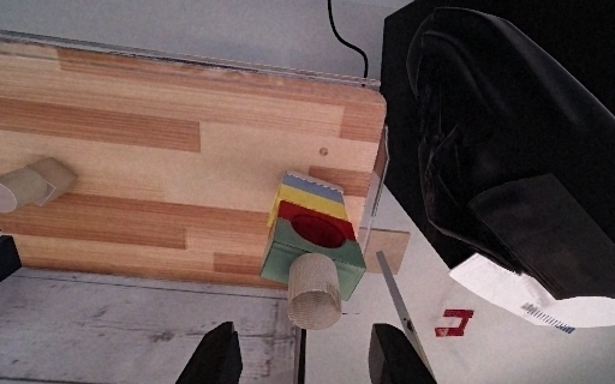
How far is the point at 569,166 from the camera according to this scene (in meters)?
0.304

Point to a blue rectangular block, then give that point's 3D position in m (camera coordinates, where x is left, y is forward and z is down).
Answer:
(314, 187), at (-0.006, 0.258, -0.004)

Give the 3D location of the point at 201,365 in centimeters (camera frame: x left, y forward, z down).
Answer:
(3.3, 8.6, 5.4)

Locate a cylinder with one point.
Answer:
(303,309)

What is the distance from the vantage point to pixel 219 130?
0.262 meters

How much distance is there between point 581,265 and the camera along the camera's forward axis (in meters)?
0.356

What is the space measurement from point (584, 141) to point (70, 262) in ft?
1.938

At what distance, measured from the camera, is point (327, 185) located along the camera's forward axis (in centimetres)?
27.5

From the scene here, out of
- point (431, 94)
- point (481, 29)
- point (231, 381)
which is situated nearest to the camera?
point (231, 381)

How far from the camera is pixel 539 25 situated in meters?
0.274

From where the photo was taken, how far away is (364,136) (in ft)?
0.873

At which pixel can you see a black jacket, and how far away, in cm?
(501, 193), 30.1 cm

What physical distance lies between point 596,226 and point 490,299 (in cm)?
16.9

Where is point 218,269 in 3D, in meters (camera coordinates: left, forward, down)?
(0.108, 0.331, 0.093)

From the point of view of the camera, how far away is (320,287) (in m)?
0.136

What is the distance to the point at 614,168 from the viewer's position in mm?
308

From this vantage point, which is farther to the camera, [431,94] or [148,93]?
[431,94]

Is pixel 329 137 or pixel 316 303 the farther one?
pixel 329 137

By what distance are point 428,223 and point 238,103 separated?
374mm

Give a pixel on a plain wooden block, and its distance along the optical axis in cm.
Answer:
(16,181), 22.7 cm

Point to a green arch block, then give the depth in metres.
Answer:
(351, 263), 0.166 metres

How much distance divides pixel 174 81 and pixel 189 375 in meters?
0.236
